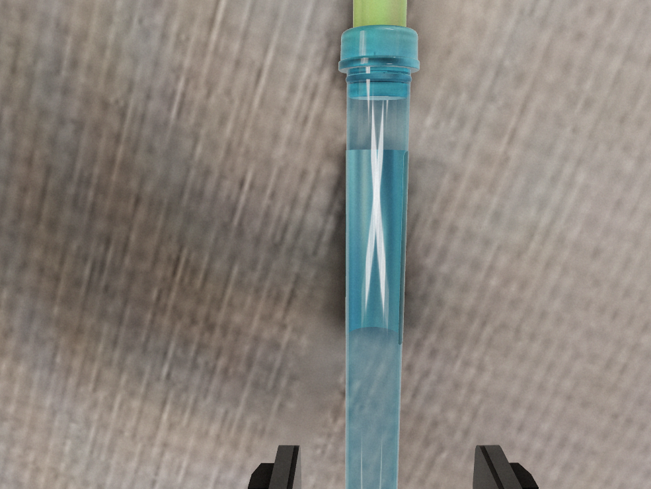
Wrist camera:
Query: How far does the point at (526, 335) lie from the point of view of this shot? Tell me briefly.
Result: 21.7 centimetres from the camera.
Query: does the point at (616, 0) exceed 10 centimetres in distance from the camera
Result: Yep
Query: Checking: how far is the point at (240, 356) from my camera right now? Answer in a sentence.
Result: It's 22.6 centimetres away.
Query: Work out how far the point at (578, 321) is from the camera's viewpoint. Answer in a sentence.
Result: It's about 21.5 centimetres away.
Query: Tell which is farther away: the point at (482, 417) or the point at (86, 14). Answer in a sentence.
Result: The point at (482, 417) is farther.
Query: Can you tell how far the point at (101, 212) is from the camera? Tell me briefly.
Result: Roughly 21.2 centimetres from the viewpoint.
